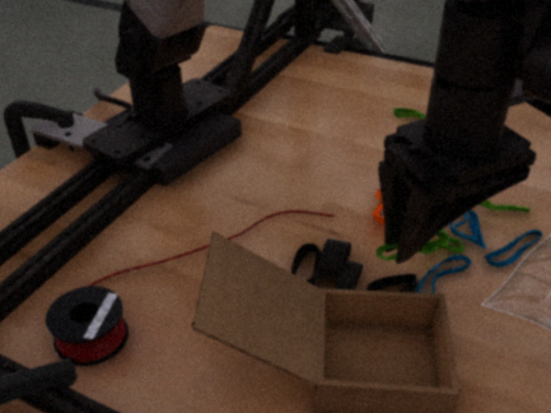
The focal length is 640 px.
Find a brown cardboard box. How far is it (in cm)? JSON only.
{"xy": [340, 342], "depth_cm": 55.9}
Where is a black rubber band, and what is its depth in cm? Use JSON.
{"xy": [337, 249], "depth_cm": 61.6}
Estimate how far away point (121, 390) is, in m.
0.531
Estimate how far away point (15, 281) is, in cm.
61.1
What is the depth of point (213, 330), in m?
0.454
